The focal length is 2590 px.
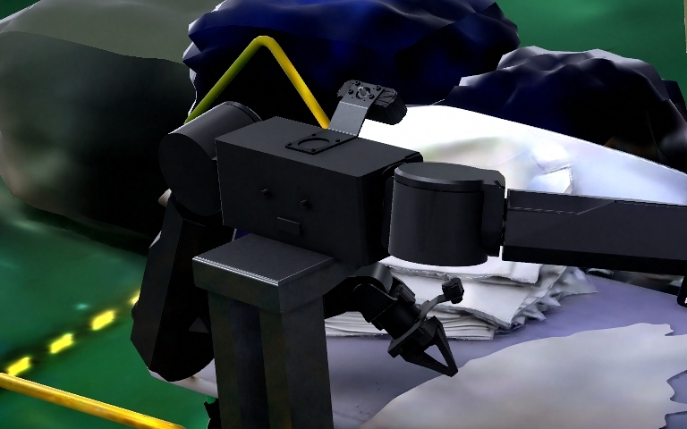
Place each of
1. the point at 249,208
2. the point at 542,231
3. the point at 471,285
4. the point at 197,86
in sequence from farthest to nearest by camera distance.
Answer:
the point at 197,86
the point at 471,285
the point at 249,208
the point at 542,231

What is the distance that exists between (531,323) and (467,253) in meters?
0.949

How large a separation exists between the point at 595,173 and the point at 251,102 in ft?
4.235

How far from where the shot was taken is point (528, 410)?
145.15 inches

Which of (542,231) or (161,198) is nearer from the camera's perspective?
(542,231)

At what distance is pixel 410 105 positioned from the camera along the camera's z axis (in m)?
4.383

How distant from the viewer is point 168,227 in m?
3.448

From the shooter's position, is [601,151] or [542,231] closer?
[542,231]

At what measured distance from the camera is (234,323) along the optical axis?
3.218m

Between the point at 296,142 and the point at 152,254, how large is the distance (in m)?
0.385

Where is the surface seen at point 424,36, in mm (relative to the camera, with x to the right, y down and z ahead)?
(159, -351, 5088)

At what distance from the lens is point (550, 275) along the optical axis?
13.277 feet

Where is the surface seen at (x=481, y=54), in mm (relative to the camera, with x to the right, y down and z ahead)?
(277, -322, 5180)

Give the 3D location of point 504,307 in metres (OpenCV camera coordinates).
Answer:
(0.246, 0.143, 3.958)

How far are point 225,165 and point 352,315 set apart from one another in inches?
31.01

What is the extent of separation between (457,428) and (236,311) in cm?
55.3

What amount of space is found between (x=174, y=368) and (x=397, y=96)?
0.610 metres

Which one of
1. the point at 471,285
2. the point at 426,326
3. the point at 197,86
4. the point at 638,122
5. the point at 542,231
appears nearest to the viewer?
the point at 542,231

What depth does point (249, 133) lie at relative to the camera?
3.280 meters

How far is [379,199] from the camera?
312.9 cm

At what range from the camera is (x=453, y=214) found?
3.045 meters

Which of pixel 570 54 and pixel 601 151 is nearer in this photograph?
pixel 601 151

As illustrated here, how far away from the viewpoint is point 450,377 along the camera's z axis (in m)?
3.815
